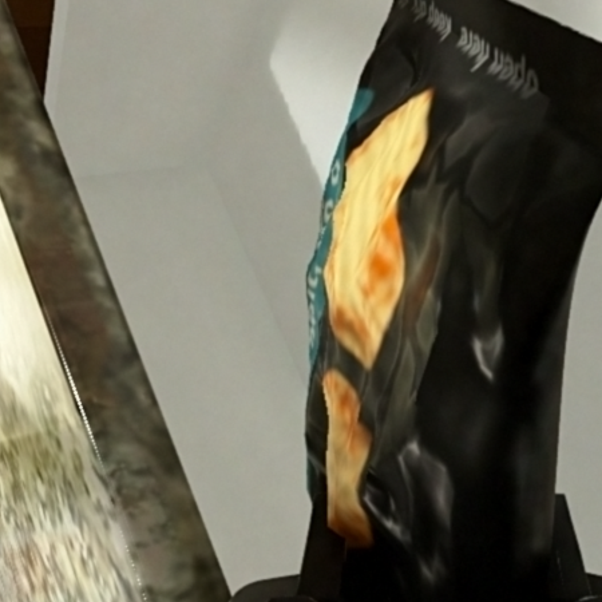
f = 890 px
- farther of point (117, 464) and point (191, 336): Point (191, 336)
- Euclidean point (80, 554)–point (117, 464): 0.07 metres
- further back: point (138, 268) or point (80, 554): Point (138, 268)
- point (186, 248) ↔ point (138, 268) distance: 0.03 metres
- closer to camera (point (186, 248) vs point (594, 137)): Point (594, 137)
